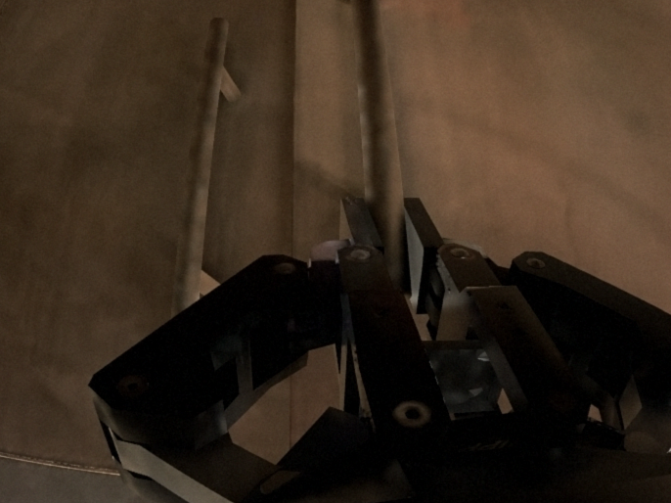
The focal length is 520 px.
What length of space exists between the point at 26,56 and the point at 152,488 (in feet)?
1.584

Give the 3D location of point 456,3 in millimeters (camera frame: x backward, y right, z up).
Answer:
(-236, 62, 125)

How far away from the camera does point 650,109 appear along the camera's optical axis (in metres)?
0.198

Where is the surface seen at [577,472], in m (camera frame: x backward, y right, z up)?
(-0.063, 0.034, -0.031)

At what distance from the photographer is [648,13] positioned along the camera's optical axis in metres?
0.221

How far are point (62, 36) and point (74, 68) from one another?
0.220 feet

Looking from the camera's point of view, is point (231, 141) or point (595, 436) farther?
point (231, 141)

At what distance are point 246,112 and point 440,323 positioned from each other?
21.6 cm

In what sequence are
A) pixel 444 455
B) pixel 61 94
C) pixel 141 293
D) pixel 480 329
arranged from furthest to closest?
pixel 61 94, pixel 141 293, pixel 480 329, pixel 444 455

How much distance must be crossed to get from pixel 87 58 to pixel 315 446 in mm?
406

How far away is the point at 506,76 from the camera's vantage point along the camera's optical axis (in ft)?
0.701

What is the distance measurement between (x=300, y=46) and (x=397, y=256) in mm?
139

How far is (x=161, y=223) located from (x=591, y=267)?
0.726ft

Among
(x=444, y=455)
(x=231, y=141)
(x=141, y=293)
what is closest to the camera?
(x=444, y=455)

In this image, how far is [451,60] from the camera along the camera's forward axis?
22.1 cm

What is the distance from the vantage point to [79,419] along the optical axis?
246mm

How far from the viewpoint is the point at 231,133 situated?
294 mm

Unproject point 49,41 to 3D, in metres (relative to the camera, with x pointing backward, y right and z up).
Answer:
(-0.411, -0.270, 0.201)

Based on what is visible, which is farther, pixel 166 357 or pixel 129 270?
pixel 129 270

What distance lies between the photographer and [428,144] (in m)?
0.204

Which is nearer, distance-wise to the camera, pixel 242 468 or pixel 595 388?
pixel 242 468

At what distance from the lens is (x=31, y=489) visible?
9.27 inches

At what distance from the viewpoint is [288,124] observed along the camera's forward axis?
285mm
